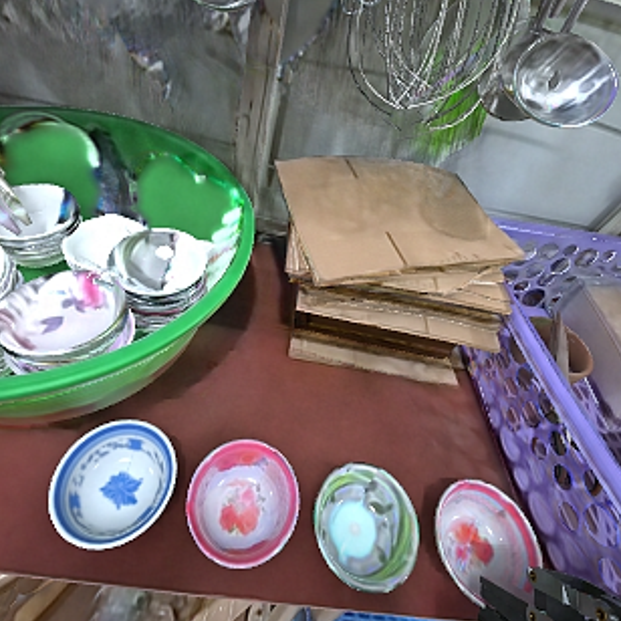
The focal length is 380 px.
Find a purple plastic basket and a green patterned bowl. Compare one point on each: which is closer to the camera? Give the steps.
Purple plastic basket: at (593, 531), depth ≈ 36.0 cm
Green patterned bowl: at (355, 545), depth ≈ 31.0 cm
Depths: 31.0 < 36.0
Answer: green patterned bowl
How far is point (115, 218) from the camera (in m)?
0.441
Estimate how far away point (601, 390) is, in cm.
46.5
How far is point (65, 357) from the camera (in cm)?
26.1
